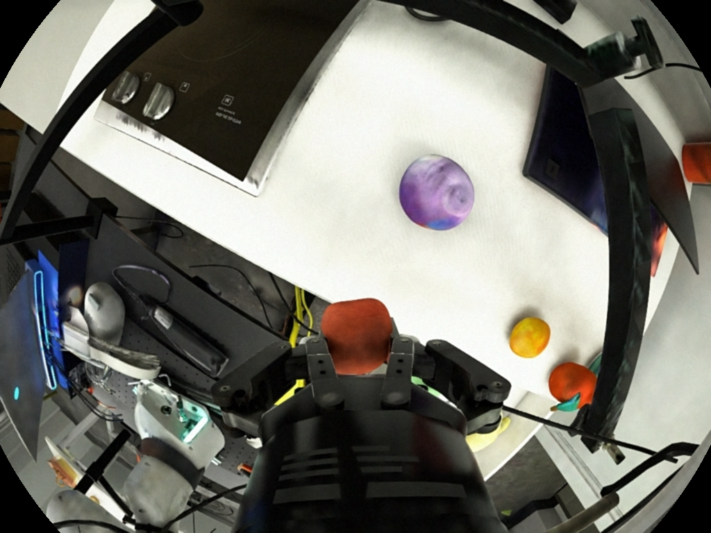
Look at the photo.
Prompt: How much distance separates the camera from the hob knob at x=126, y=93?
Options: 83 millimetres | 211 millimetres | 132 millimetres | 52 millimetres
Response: 211 millimetres

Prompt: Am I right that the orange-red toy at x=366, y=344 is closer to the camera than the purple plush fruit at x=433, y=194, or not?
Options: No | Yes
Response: Yes

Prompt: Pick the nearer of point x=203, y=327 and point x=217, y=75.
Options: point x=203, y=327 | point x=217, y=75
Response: point x=217, y=75

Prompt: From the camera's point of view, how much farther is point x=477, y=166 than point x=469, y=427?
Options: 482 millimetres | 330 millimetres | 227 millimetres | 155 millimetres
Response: 155 millimetres

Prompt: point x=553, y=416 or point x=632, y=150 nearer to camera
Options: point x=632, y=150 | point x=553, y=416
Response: point x=632, y=150

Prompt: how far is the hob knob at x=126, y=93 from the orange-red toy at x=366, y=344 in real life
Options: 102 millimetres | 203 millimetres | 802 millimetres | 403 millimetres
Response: 403 millimetres

